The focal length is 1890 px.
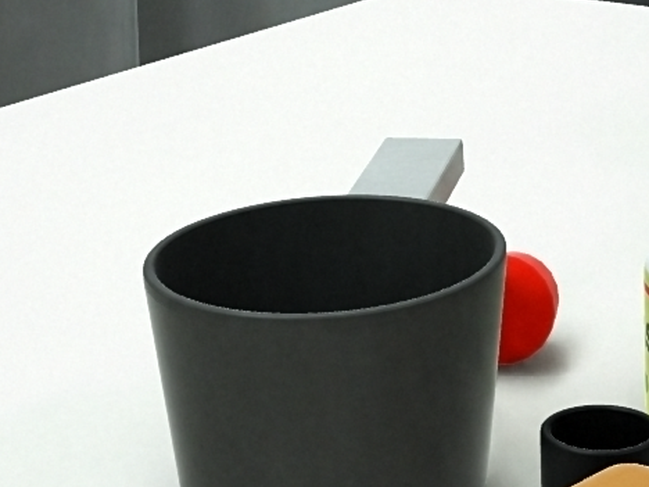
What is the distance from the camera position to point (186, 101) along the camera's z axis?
0.916 m

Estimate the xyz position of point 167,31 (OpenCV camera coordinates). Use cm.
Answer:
(-17.2, -23.1, 206.6)

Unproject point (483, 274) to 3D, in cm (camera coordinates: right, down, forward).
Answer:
(4.0, 0.8, 47.6)

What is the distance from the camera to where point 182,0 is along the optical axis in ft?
6.746

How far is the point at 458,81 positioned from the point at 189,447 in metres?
0.473

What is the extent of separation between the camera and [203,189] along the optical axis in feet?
2.568

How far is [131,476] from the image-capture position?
532 millimetres

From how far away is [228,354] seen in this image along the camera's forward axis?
46.3 cm

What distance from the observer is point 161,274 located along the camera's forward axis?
1.653 feet

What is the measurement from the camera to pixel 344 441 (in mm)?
468

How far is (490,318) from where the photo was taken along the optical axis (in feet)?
1.589
